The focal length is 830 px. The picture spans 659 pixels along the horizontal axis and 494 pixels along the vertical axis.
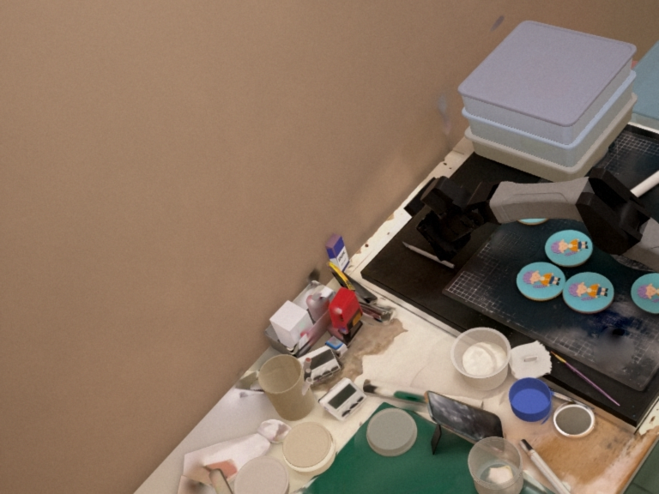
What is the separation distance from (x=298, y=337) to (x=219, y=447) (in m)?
0.275

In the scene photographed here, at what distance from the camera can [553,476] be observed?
1.449 m

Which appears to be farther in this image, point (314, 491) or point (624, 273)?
point (624, 273)

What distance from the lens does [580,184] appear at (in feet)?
4.661

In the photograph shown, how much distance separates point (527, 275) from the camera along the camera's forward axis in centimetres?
172.6

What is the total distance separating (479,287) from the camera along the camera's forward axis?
5.743 ft

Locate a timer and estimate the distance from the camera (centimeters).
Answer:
(335,400), 163.0 centimeters

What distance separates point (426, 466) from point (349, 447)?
6.18 inches

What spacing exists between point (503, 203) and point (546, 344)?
310mm

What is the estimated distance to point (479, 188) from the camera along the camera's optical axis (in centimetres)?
157.4

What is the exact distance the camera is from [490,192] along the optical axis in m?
1.549

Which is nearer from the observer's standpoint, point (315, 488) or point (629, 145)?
point (315, 488)

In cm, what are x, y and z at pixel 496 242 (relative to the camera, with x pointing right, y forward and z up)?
(36.6, 182.2, 1.0)

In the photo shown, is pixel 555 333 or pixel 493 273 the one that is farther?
pixel 493 273

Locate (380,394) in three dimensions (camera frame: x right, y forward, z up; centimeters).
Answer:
(10.2, 165.1, -29.4)

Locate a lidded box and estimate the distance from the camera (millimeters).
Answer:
[480,129], 1939 millimeters

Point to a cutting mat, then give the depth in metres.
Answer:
(619, 339), 1.589 metres

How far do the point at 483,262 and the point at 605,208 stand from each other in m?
0.438

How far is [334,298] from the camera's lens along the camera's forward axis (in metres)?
1.711

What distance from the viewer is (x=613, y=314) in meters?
1.628
